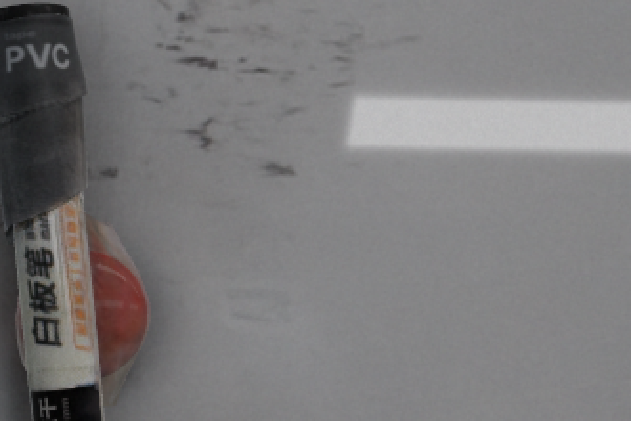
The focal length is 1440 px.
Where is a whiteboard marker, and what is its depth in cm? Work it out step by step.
Pixel: (65, 310)
Edge pixels: (17, 335), (150, 318)
Size in the image = sqrt((150 - 17)**2 + (335 - 318)**2) = 134 px
True size ~ 2.9 cm
Depth = focal length * true size / size in the image = 1440 * 2.9 / 134 = 31.2 cm
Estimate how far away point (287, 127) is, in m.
0.328
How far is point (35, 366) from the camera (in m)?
0.300
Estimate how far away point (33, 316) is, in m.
0.300
